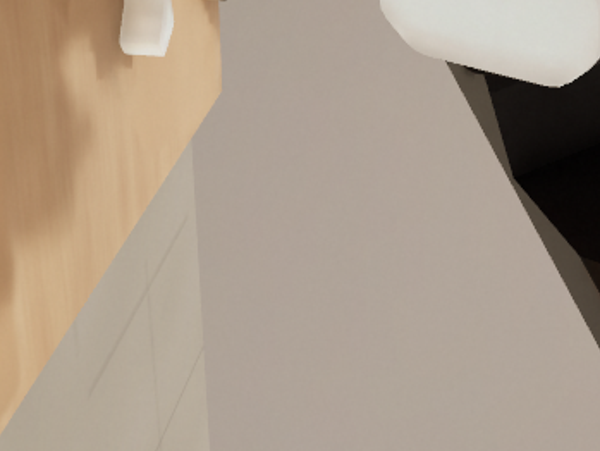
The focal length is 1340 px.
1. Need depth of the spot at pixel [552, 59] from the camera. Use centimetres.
19 cm
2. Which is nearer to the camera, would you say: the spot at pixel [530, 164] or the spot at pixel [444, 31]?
the spot at pixel [444, 31]
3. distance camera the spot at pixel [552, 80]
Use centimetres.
19 cm
